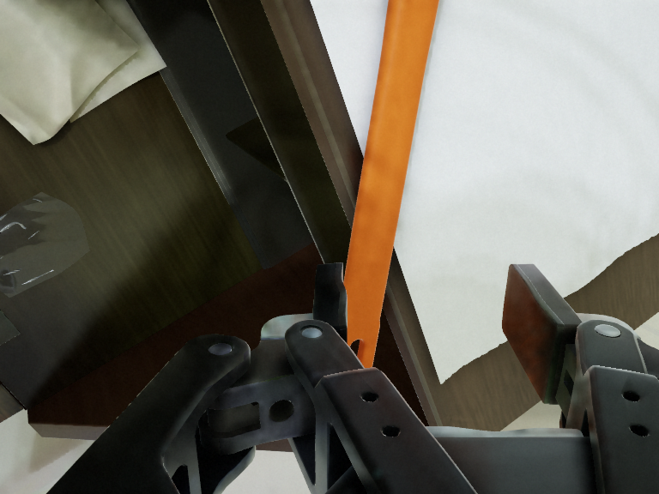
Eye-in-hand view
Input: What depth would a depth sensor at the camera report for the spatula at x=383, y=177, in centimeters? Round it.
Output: The spatula at x=383, y=177 appears at a camera distance of 23 cm.
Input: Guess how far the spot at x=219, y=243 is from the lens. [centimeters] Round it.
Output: The spot at x=219, y=243 has a depth from the camera of 51 cm.
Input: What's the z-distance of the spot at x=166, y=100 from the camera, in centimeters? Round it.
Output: The depth of the spot at x=166, y=100 is 44 cm.
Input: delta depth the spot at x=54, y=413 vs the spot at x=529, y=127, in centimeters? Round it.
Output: Along the optical axis, the spot at x=54, y=413 is offset behind the spot at x=529, y=127 by 21 cm.
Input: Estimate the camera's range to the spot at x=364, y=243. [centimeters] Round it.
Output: The distance from the camera to the spot at x=364, y=243 comes out to 24 cm.
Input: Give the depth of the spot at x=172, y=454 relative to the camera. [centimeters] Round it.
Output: Looking through the camera, the spot at x=172, y=454 is about 10 cm away.
